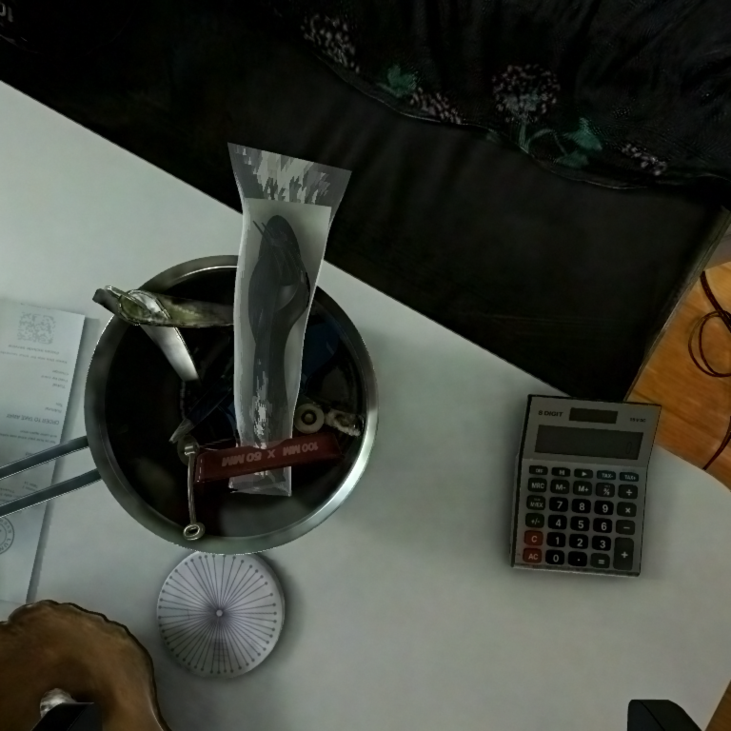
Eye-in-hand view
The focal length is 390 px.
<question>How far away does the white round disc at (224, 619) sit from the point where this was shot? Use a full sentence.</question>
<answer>From where the picture was taken, the white round disc at (224, 619) is about 0.316 metres away.</answer>
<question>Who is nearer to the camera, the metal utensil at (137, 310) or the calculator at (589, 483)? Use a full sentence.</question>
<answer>In this photo, of the metal utensil at (137, 310) and the calculator at (589, 483), the one closer to the camera is the metal utensil.</answer>
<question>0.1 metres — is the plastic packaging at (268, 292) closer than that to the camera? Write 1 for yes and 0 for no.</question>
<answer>0</answer>
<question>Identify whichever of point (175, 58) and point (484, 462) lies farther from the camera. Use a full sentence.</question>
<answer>Comparing point (175, 58) with point (484, 462), the object at greater depth is point (175, 58).</answer>
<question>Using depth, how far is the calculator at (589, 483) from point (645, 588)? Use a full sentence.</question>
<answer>The actual distance between the calculator at (589, 483) and point (645, 588) is close to 0.108 metres.</answer>
